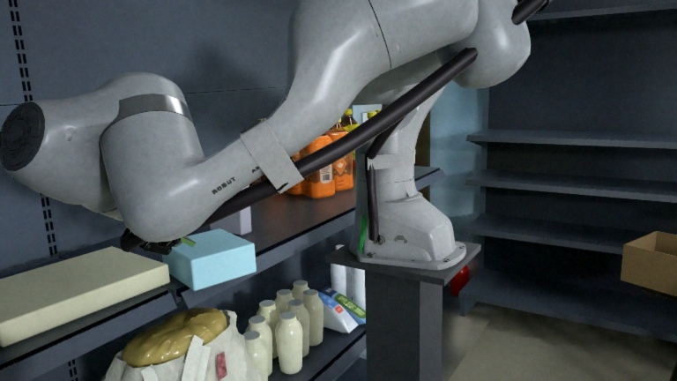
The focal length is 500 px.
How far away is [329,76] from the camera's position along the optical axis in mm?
475

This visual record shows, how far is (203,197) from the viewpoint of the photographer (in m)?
0.477

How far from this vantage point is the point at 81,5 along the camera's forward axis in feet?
3.366

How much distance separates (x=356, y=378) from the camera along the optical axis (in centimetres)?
204.4

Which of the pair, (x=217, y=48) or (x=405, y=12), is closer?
(x=405, y=12)

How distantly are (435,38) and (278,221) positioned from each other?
78.3 centimetres

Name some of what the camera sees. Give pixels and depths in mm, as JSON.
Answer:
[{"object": "cream-coloured bottle", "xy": [292, 358], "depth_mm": 1231}]

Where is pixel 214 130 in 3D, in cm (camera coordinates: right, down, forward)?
(-33.5, -16.1, 136.4)

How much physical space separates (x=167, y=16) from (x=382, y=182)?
0.694 m

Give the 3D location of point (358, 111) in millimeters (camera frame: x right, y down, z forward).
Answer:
(86, -341, 2185)

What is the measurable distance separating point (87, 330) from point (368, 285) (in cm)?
48.2

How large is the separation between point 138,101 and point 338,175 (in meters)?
1.015

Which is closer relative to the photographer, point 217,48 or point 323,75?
point 323,75

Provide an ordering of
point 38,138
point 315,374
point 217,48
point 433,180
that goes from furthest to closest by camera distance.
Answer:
point 433,180 → point 217,48 → point 315,374 → point 38,138

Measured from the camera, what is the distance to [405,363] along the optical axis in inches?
37.63

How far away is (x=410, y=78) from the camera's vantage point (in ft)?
2.643

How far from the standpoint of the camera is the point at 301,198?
143.1 centimetres

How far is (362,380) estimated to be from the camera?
2031 millimetres
